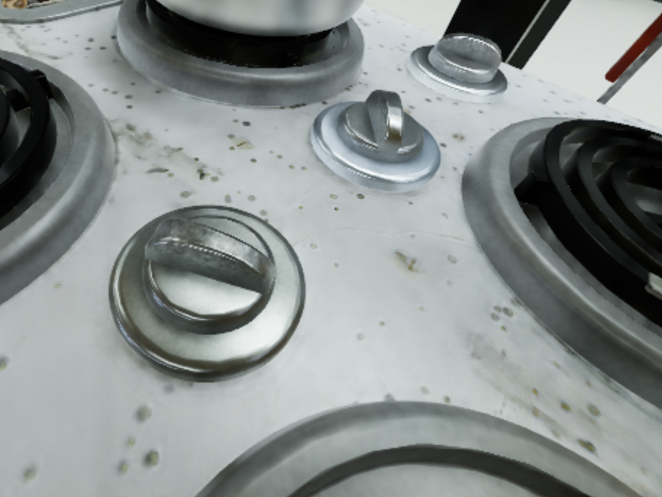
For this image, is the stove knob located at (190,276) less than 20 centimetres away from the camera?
Yes
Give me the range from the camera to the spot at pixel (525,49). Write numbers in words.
One hundred thirty-two centimetres
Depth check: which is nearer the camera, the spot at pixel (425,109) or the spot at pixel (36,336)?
The spot at pixel (36,336)
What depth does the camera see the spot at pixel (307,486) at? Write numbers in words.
Seven centimetres
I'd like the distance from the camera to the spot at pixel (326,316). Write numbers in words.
Ten centimetres
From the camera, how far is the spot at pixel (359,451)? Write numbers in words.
Eight centimetres
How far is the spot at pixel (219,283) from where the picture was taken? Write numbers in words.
Nine centimetres
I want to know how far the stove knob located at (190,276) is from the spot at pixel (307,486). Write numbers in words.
Five centimetres
